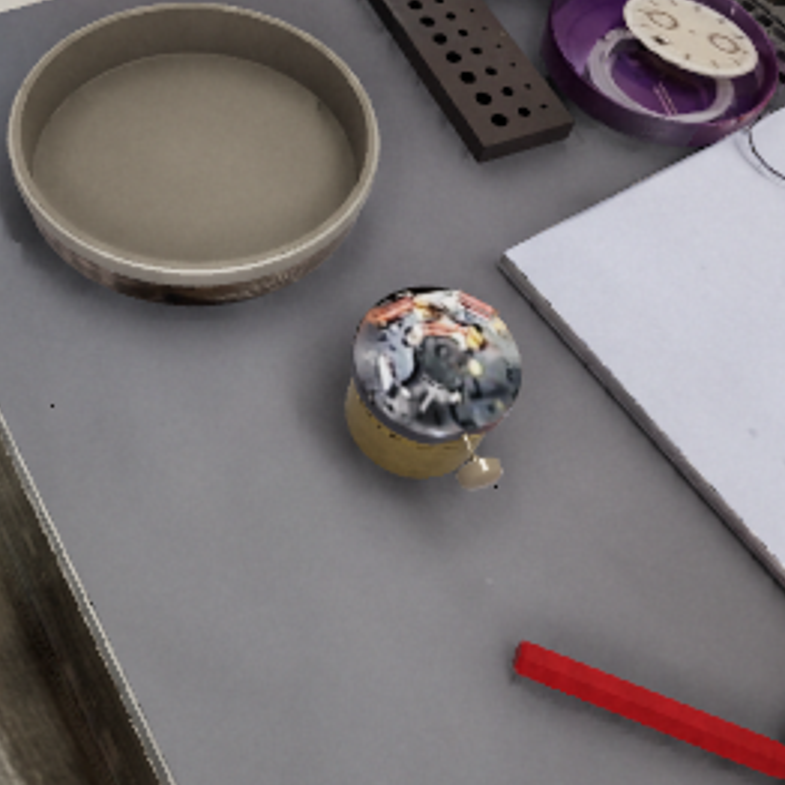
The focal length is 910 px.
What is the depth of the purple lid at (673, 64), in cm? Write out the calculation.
Actual span ≈ 5.5 cm
Endpoints: (551, 3), (763, 109)
Span in pixels = √((763 - 551)² + (109 - 3)²) = 237 px
Distance from the camera = focal length × actual span / span in pixels = 910 × 5.5 / 237 = 21.1 cm
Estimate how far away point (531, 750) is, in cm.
13.0
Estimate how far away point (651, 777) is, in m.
0.130
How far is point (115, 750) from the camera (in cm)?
19.4
